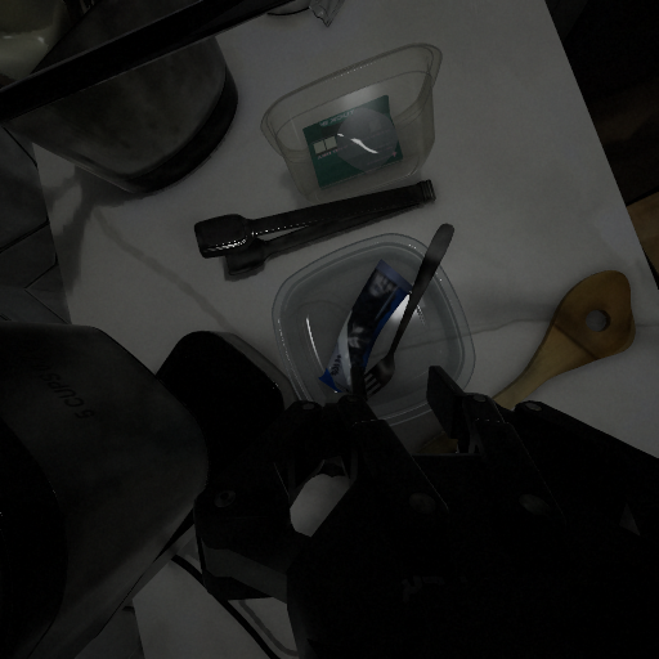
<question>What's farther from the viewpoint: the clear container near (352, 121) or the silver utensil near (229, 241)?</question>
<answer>silver utensil</answer>
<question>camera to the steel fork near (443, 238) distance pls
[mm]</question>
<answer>246</answer>
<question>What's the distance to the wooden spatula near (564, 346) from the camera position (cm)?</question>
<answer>27.5</answer>
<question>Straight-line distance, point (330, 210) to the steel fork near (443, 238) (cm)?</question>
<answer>11.1</answer>
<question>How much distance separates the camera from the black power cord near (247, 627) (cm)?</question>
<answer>30.6</answer>
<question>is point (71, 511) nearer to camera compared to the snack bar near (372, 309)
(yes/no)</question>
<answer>yes</answer>
